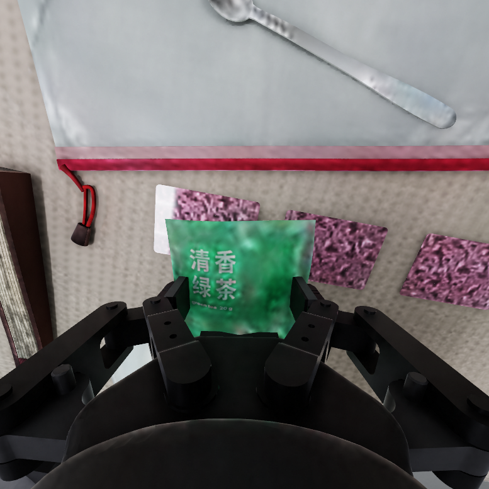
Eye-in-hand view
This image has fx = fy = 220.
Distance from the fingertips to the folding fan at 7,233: 7.5 inches.
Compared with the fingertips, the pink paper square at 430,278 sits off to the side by 6.6 inches right.
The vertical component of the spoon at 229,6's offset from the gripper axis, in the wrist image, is 6.8 inches up.
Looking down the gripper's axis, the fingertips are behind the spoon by 1.7 inches.
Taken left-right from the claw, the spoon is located 0.3 inches left.
